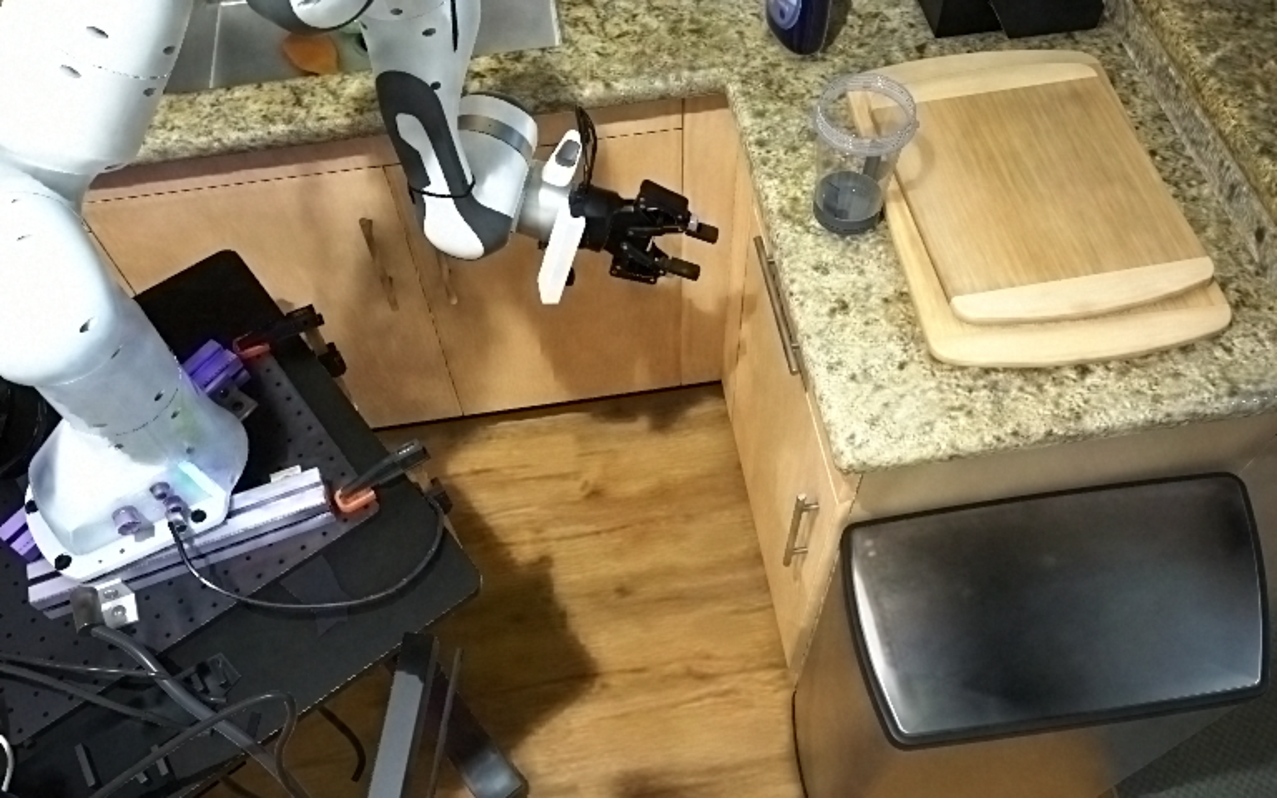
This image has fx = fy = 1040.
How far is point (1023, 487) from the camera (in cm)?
120.6
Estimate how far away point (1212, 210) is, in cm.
117.2
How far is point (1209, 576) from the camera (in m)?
1.154
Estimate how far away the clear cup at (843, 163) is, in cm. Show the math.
Real span ~ 16.9 cm
Opposite edges: (818, 222), (883, 76)
Span in pixels = sqrt((883 - 818)**2 + (222 - 76)**2) = 160 px
Depth = focal length * real span / span in pixels = 1040 * 16.9 / 160 = 109.8 cm
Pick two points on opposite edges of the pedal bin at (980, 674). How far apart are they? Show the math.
Real span ~ 59.0 cm
Opposite edges: (799, 678), (1270, 619)
Span in pixels = sqrt((1270 - 799)**2 + (678 - 619)**2) = 475 px
